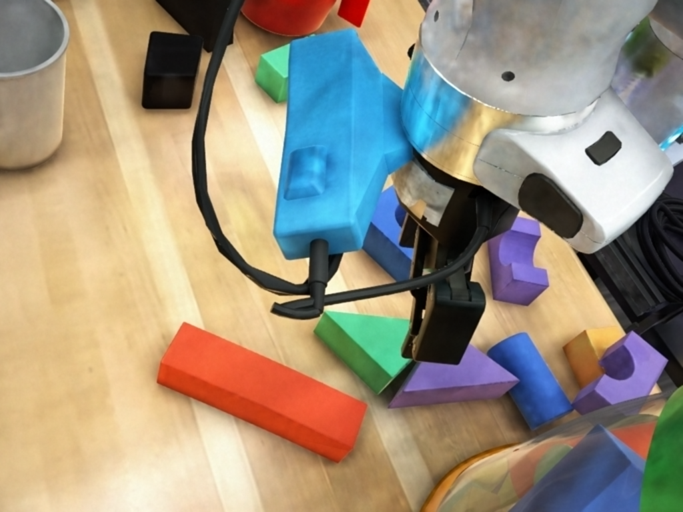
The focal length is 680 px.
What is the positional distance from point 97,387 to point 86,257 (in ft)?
0.368

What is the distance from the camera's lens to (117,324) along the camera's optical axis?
52.2 centimetres

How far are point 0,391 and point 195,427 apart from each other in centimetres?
13.6

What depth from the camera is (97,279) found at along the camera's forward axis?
21.15 inches

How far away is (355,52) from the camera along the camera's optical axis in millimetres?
356

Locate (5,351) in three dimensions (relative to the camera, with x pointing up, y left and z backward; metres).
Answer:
(-0.068, 0.241, -0.487)

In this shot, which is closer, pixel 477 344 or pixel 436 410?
pixel 436 410

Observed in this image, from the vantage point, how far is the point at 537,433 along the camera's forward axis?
1.892 feet

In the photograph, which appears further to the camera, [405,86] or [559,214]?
[405,86]

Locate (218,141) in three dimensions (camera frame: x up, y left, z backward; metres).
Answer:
(0.110, 0.118, -0.651)

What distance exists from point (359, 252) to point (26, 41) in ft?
1.087

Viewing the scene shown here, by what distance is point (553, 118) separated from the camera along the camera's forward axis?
0.285 metres

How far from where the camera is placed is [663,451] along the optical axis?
0.285 metres

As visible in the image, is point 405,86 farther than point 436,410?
No

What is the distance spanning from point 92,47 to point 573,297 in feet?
1.754

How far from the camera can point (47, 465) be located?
0.454 metres

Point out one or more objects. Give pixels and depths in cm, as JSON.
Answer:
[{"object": "purple triangle block", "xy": [425, 385], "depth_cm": 52.7}, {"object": "long red block", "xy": [290, 417], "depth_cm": 48.2}, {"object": "green triangle block", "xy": [379, 343], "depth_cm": 53.5}, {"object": "blue cylinder block", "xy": [533, 398], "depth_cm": 55.7}, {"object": "black case", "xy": [175, 69], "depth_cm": 62.2}, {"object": "purple arch block", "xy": [509, 271], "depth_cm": 62.1}]

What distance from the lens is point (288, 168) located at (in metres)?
0.313
